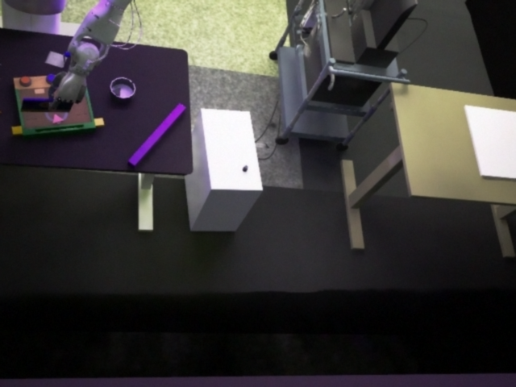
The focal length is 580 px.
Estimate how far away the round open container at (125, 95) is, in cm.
245.4
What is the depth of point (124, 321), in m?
2.721
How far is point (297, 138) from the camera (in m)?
3.452
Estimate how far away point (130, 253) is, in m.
2.865
